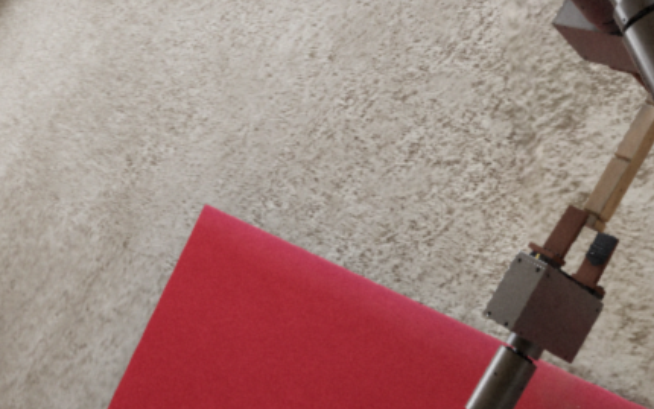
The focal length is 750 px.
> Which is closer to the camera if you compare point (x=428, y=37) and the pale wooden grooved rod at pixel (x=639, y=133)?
the pale wooden grooved rod at pixel (x=639, y=133)
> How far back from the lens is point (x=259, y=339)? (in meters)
around 1.9 m
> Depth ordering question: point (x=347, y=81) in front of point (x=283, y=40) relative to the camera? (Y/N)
Y
